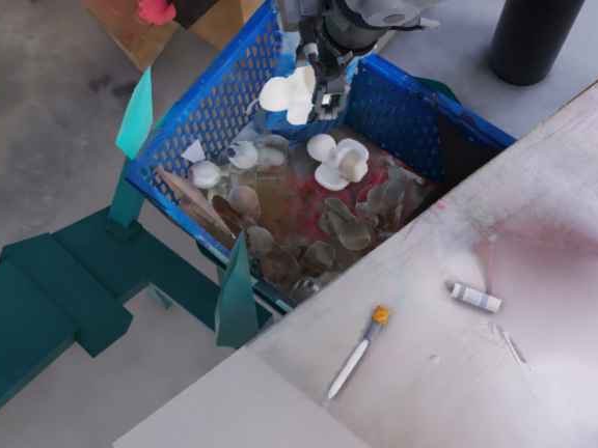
i need the depth for the surface at (106, 254)
Tell me briefly.
5 ft, roughly.
between the surface at (338, 256) and the small orange tipped brush located at (377, 320) which is further from camera
Answer in a sentence.
The surface at (338, 256) is farther.
Tell me the distance from the camera to the surface at (433, 173). Tell me briefly.
5 ft.
Please report the distance between the lens and the surface at (235, 40). Tell me briefly.
Roughly 4 ft from the viewpoint.
distance from camera to the surface at (296, 211)? Answer in a sentence.
The depth is 5 ft.
